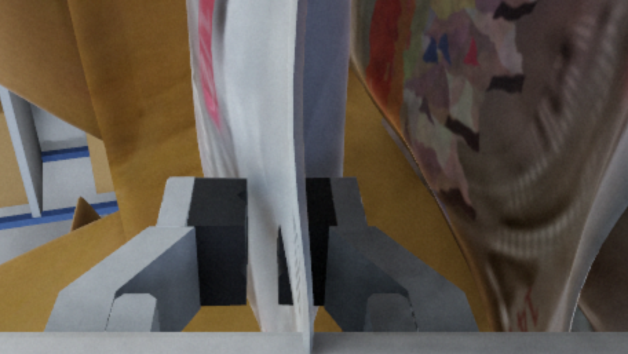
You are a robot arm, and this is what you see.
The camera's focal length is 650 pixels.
The depth of the point at <251, 81> is 9.3cm.
Measured in 3D, the distance from the point at <362, 132> to the point at <157, 179> is 13.3cm.
Of the point at <394, 157> and the point at <362, 345>, the one nearer the lens is the point at <362, 345>.
